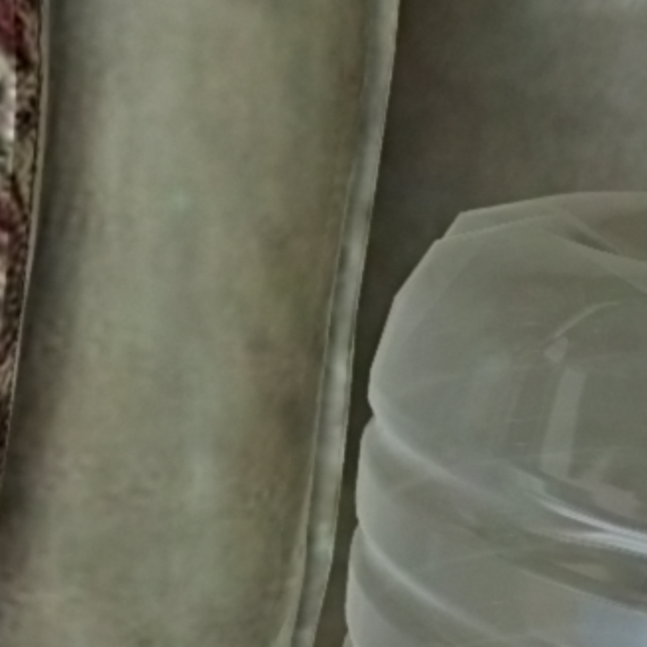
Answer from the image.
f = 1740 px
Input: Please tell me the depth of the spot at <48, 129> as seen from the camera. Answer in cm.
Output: Close to 27.4 cm.
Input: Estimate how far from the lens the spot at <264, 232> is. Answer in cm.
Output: The camera is 29.4 cm from the spot at <264, 232>.
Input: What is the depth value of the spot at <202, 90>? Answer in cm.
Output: 28.0 cm, roughly.
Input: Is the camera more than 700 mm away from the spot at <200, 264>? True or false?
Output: False
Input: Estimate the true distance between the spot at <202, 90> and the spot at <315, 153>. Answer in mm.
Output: ~26 mm
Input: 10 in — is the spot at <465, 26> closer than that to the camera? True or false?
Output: False
